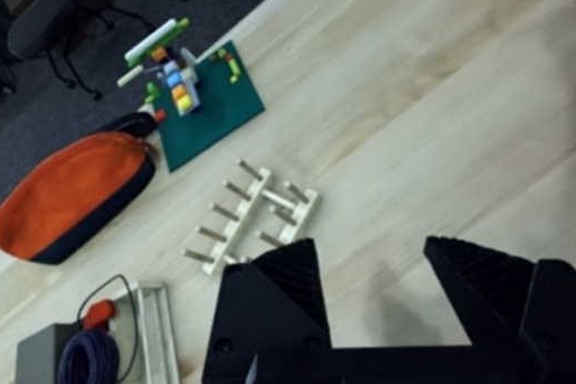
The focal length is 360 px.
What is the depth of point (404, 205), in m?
0.35
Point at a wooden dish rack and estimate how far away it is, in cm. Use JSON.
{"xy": [299, 223], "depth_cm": 36.9}
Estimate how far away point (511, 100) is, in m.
0.34
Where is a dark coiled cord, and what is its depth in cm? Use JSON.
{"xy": [100, 352], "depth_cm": 35.6}
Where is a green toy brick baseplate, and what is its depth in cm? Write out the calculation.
Position in the image: (189, 102)
Edge pixels: (156, 30), (220, 140)
Apparent span = sqrt((220 - 156)^2 + (140 - 30)^2) = 127 px
Physical span ≈ 15.7 cm
Distance = focal length * physical span / apparent span = 360 * 15.7 / 127 = 44.5 cm
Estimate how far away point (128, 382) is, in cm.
37.3
